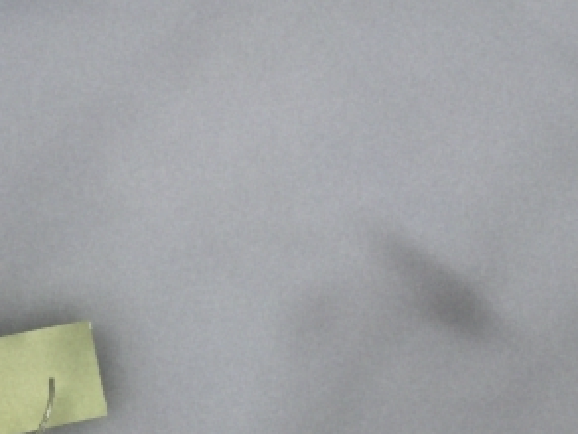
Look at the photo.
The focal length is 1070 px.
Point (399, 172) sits 235 mm from the camera.
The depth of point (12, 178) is 222 mm.
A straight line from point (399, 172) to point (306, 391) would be 51 mm long.
